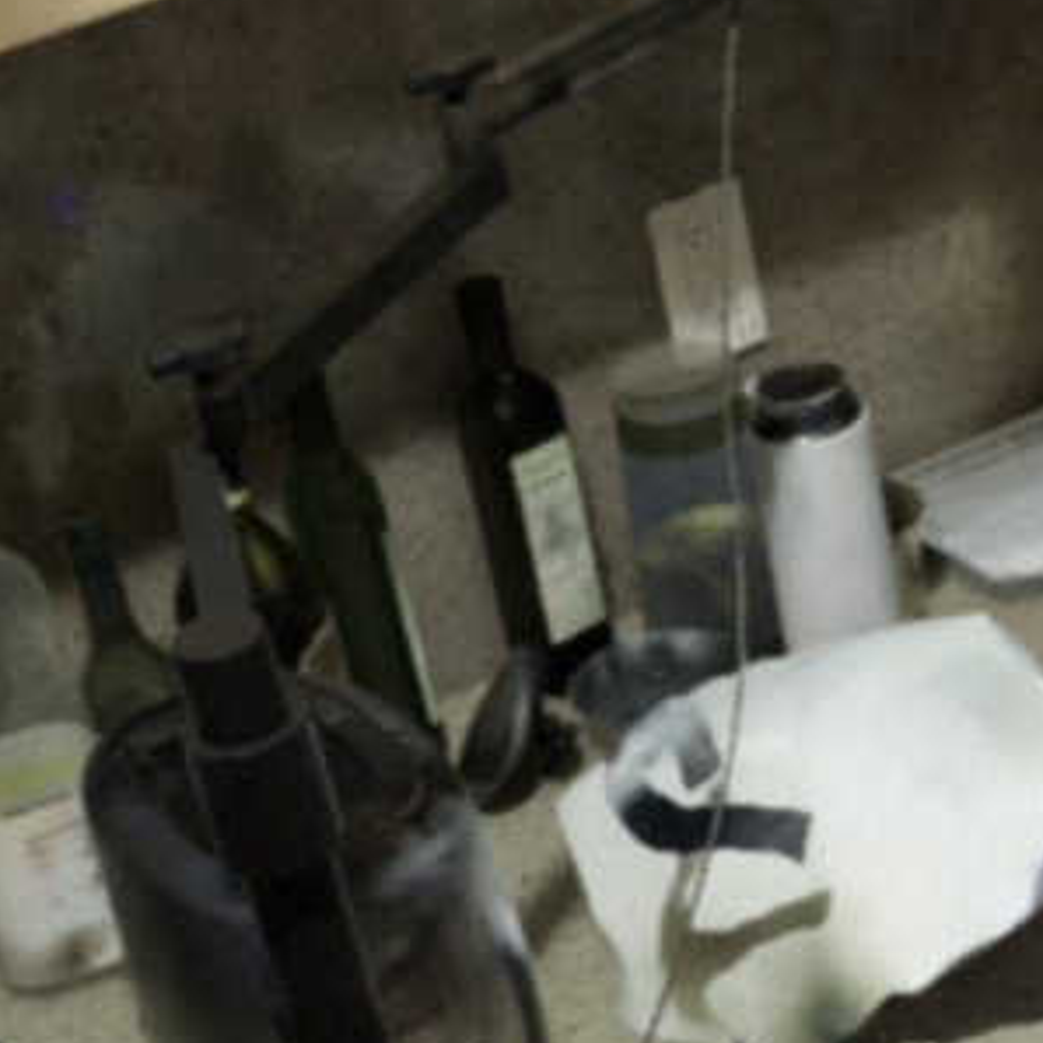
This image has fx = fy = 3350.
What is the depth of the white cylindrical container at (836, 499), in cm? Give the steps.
Actual size: about 7.3 cm
Edges: (760, 514), (881, 491)
Size in pixels = sqrt((881 - 760)^2 + (514 - 491)^2) = 123 px
Distance = focal length * actual size / size in pixels = 3350 * 7.3 / 123 = 198.8 cm
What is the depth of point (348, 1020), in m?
1.192
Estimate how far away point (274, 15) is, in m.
1.922
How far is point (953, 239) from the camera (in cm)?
227.3
